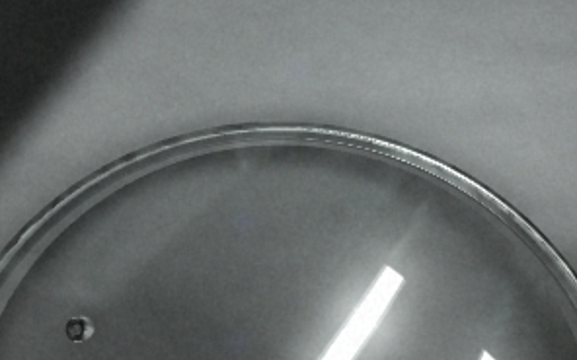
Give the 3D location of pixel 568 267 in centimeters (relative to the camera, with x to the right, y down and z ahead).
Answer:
(9.3, 3.0, 11.6)

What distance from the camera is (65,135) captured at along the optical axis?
0.511ft

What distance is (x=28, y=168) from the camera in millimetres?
155

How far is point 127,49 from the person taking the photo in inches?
6.26

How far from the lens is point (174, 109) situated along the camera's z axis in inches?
6.10

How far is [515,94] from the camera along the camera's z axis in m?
0.149

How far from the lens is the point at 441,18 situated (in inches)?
6.09

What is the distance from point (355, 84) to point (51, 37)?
123 mm

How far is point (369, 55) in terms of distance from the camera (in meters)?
0.154

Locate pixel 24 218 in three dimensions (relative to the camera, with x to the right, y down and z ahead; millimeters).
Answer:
(-105, 18, 152)

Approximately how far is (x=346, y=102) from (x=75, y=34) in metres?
0.112

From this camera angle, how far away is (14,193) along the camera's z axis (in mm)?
153

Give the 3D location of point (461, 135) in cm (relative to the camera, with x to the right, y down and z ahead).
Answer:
(7.0, -1.5, 14.8)

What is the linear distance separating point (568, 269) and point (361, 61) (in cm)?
10.6

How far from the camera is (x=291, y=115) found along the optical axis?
0.500 feet
